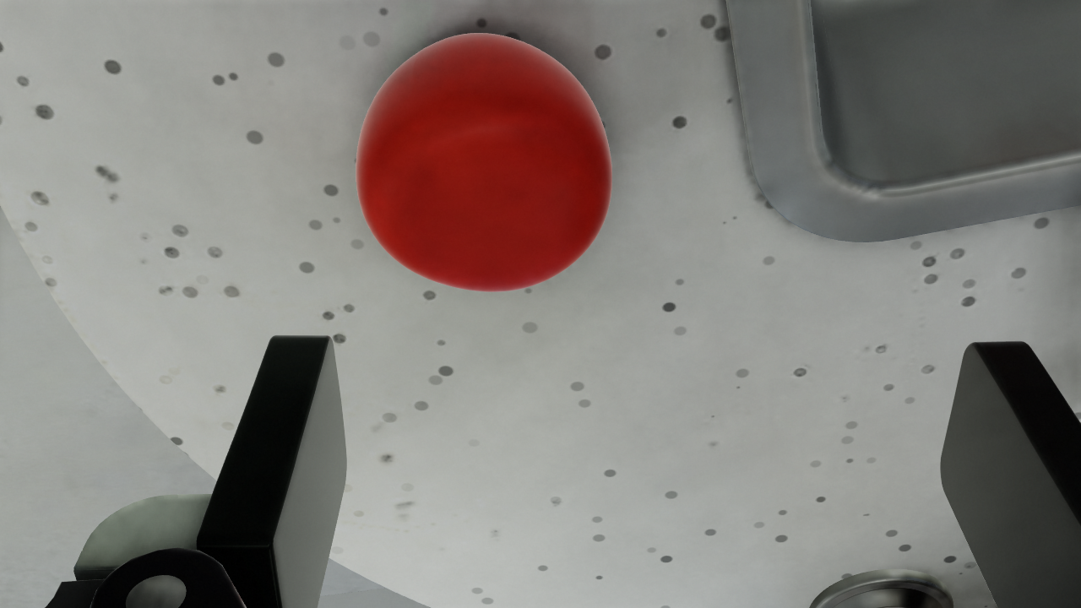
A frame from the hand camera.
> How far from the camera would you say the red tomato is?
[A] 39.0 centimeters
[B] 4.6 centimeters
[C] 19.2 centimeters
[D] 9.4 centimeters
C
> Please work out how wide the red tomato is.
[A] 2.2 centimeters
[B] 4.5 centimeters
B
